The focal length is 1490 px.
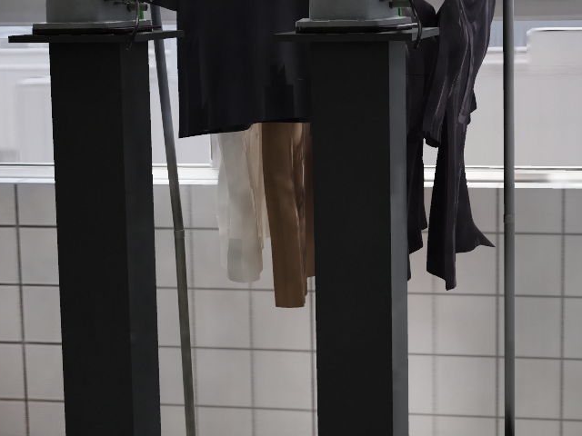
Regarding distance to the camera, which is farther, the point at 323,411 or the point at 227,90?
the point at 227,90

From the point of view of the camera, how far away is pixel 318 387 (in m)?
2.505

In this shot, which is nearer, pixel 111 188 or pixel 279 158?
pixel 111 188

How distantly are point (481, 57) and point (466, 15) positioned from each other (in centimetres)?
15.9

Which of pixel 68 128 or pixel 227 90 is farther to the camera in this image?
pixel 227 90

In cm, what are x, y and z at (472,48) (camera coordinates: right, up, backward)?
(37.5, 35.0, -307.4)

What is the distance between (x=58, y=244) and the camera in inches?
102.10

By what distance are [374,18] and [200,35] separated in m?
0.597

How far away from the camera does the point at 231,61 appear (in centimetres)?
287.3

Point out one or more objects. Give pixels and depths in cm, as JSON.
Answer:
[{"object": "garment rack", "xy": [509, 375], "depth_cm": 319.1}]

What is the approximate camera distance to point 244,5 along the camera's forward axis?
2848 mm

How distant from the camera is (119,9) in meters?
2.550

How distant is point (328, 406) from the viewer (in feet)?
8.221

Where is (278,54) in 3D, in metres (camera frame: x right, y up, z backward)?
(-0.024, 0.315, -2.857)

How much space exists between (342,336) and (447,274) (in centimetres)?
55.4

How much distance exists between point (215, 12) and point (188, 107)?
0.629 feet

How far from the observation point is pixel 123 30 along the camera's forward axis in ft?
8.084

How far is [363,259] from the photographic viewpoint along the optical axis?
244.8 centimetres
